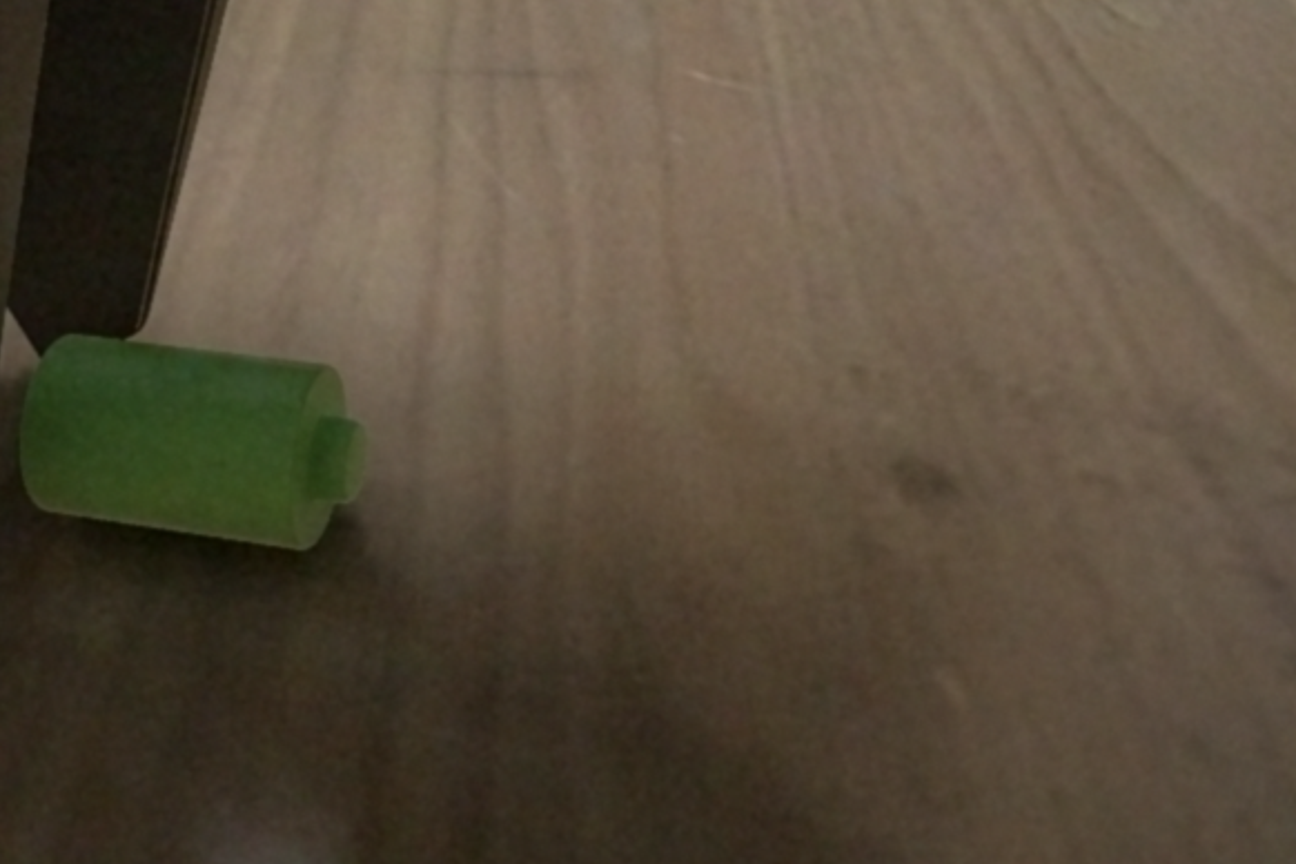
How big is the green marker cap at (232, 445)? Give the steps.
True span ≈ 3.0 cm
Edges: (22, 415), (364, 464)
Span in the image = √((364 - 22)² + (464 - 415)²) = 345 px
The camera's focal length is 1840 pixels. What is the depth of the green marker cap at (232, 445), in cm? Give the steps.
Distance = focal length · true span / span in the image = 1840 · 3.0 / 345 = 16.0 cm
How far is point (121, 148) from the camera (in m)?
0.174
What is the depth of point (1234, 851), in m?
0.136
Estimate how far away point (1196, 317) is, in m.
0.197
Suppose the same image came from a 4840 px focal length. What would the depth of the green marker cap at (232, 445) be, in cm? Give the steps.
Distance = focal length · true span / span in the image = 4840 · 3.0 / 345 = 42.1 cm
